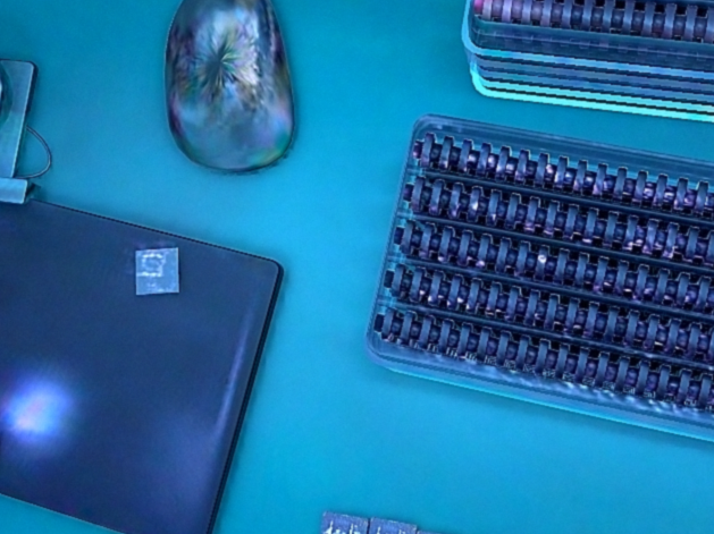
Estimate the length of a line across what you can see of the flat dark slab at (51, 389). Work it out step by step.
Physical span ≈ 25.2 cm
Endpoints: (18, 499), (105, 216)
Span in pixels = sqrt((105 - 18)^2 + (499 - 216)^2) = 296 px
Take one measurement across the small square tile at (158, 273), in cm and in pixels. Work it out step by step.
Physical span ≈ 3.8 cm
Endpoints: (158, 249), (158, 293)
Span in pixels = 293 - 249 = 44 px
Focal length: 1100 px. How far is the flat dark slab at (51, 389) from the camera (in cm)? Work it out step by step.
Distance = focal length * physical span / span in pixels = 1100 * 25.2 / 296 = 93.6 cm
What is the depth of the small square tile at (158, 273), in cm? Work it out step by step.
Distance = focal length * physical span / span in pixels = 1100 * 3.8 / 44 = 95.0 cm
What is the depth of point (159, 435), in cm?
92.1
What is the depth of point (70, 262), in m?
0.95
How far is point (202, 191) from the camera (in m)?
0.96
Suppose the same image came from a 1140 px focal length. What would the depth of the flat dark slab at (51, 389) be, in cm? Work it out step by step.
Distance = focal length * physical span / span in pixels = 1140 * 25.2 / 296 = 97.1 cm
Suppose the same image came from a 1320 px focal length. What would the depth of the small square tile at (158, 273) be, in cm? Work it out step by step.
Distance = focal length * physical span / span in pixels = 1320 * 3.8 / 44 = 114.0 cm
